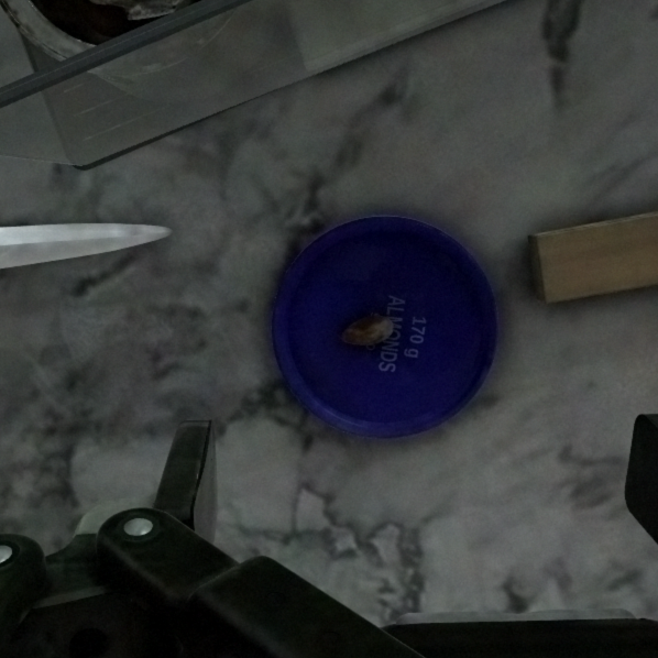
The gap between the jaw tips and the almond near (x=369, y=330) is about twelve centimetres.
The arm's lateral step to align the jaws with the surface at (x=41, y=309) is twelve centimetres to the left.
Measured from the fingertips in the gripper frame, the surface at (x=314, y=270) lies one centimetre to the left, zero centimetres up and fourteen centimetres forward.
